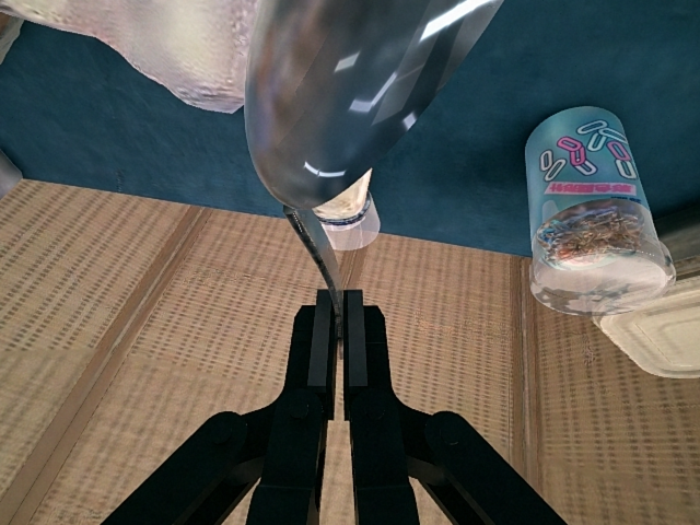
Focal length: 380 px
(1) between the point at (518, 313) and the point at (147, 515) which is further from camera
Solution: The point at (518, 313) is farther.
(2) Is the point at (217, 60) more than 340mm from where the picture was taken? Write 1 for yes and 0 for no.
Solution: 0
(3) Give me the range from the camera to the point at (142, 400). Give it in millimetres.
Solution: About 858mm.
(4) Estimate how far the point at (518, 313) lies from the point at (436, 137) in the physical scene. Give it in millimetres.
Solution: Straight line: 913mm.
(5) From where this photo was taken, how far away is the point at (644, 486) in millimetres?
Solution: It's roughly 650mm from the lens.
